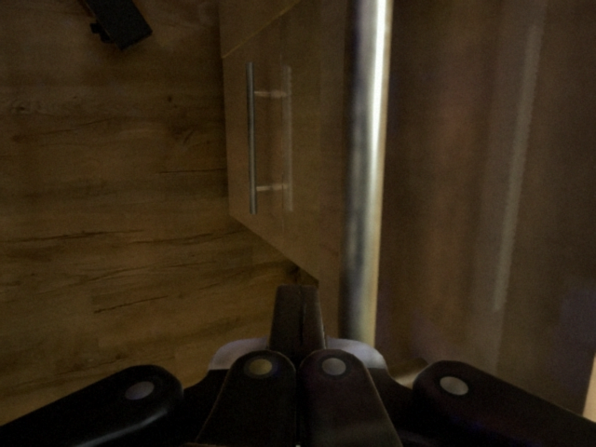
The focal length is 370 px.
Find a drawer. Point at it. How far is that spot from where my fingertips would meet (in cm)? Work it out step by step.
Where the fingertips would meet: at (297, 314), depth ≈ 11.0 cm
Drawer: at (250, 85), depth ≈ 47.9 cm
Forward = object depth - fingertip depth = 47.9 - 11.0 = 36.9 cm
Right of the fingertips ≈ -6.1 cm
Down from the fingertips ≈ -20.6 cm
Straight-line distance = √(forward² + right² + down²) = √(36.9² + (-6.1)² + (-20.6)²) = 42.7 cm
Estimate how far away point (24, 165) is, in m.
0.68
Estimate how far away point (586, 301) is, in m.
0.07
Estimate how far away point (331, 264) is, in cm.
16.8
